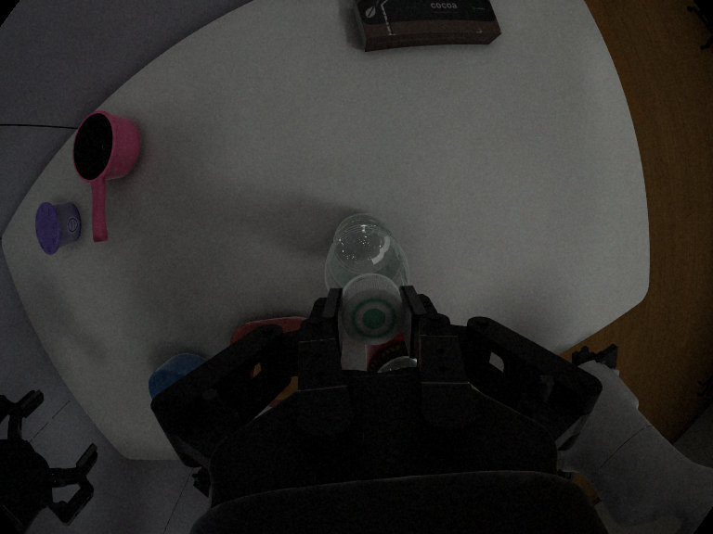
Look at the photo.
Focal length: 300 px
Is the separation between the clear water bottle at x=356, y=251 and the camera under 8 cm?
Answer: no
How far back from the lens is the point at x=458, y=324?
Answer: around 35.0 cm
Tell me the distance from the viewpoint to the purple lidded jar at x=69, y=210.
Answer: around 27.8 cm
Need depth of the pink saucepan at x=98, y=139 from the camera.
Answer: around 26.1 cm
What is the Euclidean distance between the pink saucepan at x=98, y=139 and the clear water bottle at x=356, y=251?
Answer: around 38.8 cm
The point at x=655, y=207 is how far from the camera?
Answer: around 102.9 cm
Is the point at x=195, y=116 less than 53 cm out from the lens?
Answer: yes
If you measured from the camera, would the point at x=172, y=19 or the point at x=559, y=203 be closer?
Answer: the point at x=172, y=19
